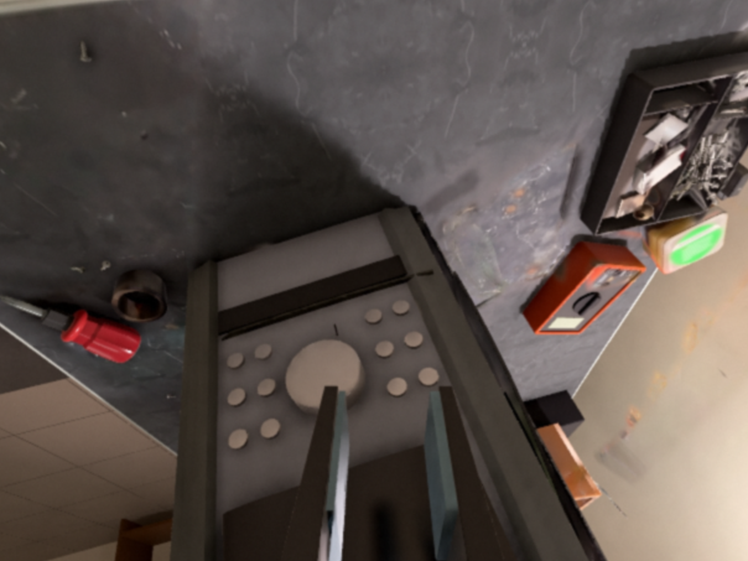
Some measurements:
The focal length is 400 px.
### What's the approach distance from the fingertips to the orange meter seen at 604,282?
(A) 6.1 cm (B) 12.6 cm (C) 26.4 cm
C

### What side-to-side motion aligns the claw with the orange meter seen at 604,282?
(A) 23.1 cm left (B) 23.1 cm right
B

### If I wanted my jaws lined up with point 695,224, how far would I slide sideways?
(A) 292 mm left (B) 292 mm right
B

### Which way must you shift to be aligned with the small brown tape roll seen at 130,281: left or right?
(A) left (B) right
A

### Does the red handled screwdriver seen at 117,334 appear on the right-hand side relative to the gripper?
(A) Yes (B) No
B

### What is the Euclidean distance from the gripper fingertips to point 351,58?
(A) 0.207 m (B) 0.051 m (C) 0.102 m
A

